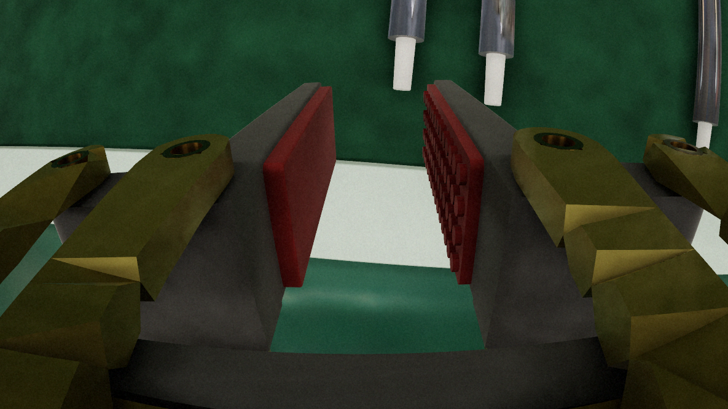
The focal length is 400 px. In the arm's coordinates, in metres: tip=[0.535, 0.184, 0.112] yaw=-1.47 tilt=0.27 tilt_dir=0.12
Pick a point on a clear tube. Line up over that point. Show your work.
Clear tube: at (706, 11)
Going straight down, the gripper lands at: (382, 123)
Error right in the picture ≈ 0.182 m
Error up in the picture ≈ 0.071 m
Picture right, in the arm's axes = (cos(yaw), sin(yaw)) = (cos(-1.47), sin(-1.47)) = (0.101, -0.995)
Picture up, in the arm's axes = (-sin(yaw), cos(yaw)) = (0.995, 0.101)
Move = error right × picture right + error up × picture up = 0.182 × (0.101, -0.995) + 0.071 × (0.995, 0.101) = (0.089, -0.174) m
Target = tip + move = (0.535, 0.184) + (0.089, -0.174) = (0.624, 0.010) m
Distance to move = √(0.089² + (-0.174)²) = 0.195 m
Already lined up (within 0.02 m)? 0.195 ≥ 0.02, so no
